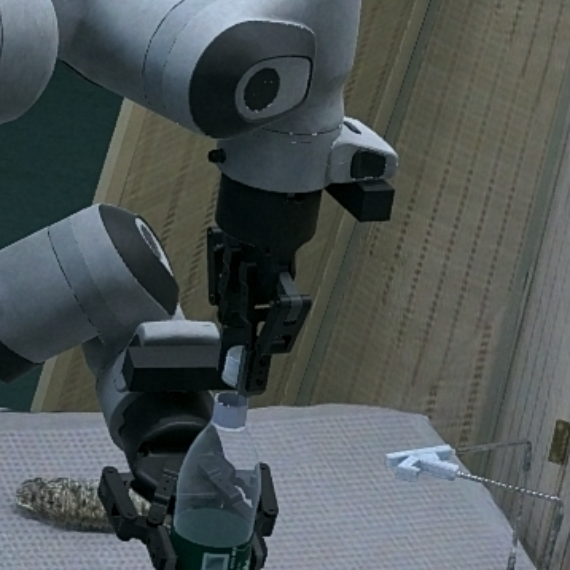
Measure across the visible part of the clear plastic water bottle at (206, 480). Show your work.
Actual size: about 6.3 cm
Edges: (178, 476), (260, 489)
Size in pixels = sqrt((260 - 178)^2 + (489 - 476)^2) = 83 px
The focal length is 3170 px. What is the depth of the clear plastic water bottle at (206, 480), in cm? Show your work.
Distance = focal length * actual size / size in pixels = 3170 * 6.3 / 83 = 240.6 cm
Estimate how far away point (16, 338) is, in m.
2.51
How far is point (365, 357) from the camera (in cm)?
381.8
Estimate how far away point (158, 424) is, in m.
2.48
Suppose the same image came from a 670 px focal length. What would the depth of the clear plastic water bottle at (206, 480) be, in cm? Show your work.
Distance = focal length * actual size / size in pixels = 670 * 6.3 / 83 = 50.9 cm
